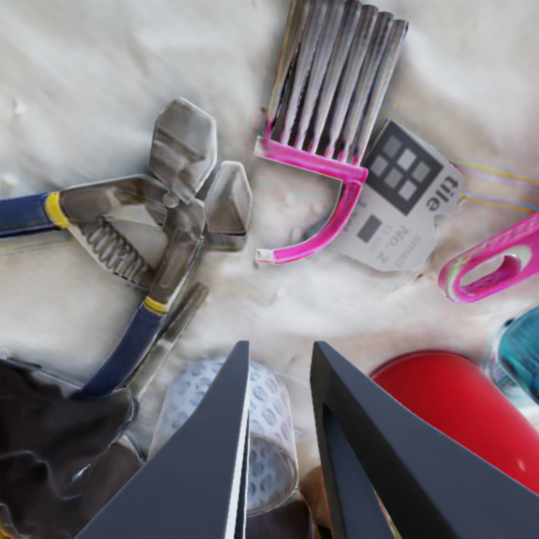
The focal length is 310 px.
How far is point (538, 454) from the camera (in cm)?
13.6
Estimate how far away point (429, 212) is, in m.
0.15
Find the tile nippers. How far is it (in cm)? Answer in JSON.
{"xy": [155, 240], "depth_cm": 14.9}
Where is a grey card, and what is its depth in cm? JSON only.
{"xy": [405, 223], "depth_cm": 15.3}
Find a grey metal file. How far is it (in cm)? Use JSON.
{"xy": [156, 355], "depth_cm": 19.0}
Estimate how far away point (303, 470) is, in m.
0.26
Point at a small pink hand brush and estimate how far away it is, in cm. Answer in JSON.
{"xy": [379, 47], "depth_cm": 11.5}
